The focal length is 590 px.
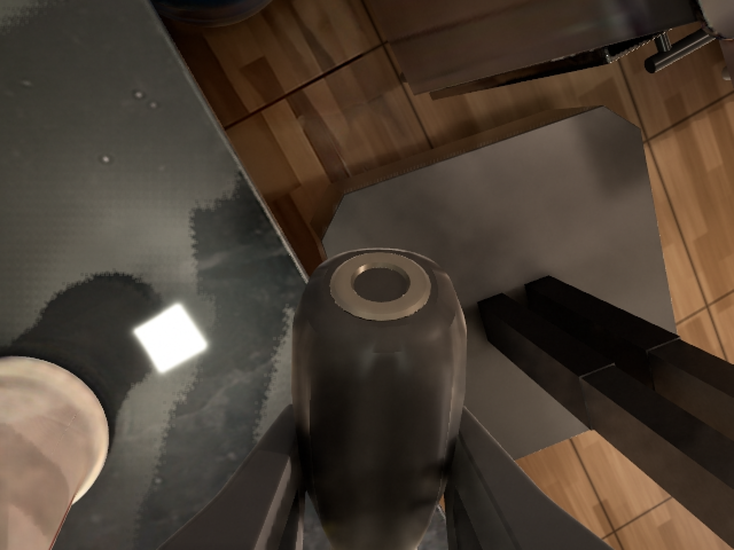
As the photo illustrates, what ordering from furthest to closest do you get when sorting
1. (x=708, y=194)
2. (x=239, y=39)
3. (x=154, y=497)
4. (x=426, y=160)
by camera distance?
1. (x=708, y=194)
2. (x=239, y=39)
3. (x=426, y=160)
4. (x=154, y=497)

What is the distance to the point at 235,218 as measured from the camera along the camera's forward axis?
0.728 feet

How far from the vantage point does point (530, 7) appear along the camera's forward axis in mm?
577

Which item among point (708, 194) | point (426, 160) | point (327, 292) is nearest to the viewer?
point (327, 292)

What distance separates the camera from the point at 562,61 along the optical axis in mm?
574

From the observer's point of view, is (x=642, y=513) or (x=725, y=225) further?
(x=642, y=513)

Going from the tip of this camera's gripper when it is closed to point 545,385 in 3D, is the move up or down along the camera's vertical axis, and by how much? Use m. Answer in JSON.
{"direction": "down", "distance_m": 0.134}

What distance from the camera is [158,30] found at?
0.203m

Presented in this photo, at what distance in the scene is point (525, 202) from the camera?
1048mm

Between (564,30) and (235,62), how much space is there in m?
0.758

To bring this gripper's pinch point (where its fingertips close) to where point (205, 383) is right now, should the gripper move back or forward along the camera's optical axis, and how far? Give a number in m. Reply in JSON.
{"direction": "forward", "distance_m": 0.123}

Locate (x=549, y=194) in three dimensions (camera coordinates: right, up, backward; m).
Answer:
(0.325, 0.144, -1.053)

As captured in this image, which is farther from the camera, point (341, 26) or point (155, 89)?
point (341, 26)

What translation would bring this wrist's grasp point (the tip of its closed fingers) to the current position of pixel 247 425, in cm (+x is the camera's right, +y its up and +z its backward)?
(-5.0, -3.3, -13.0)

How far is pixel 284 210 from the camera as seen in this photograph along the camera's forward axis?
1.217 metres

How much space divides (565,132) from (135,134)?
94.9 centimetres

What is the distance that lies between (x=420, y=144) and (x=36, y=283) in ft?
3.559

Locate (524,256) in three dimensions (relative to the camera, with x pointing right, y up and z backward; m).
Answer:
(0.285, 0.034, -1.070)

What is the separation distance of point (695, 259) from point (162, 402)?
4.835 ft

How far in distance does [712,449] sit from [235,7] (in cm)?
85.0

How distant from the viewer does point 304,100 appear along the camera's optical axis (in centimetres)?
117.6

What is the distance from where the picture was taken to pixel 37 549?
16.1 centimetres

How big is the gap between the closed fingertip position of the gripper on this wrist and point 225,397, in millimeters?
140

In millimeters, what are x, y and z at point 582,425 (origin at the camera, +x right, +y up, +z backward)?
(427, -299, -1175)

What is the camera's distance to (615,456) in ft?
4.944

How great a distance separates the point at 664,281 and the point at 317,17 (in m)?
0.840

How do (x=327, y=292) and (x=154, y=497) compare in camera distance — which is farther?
(x=154, y=497)
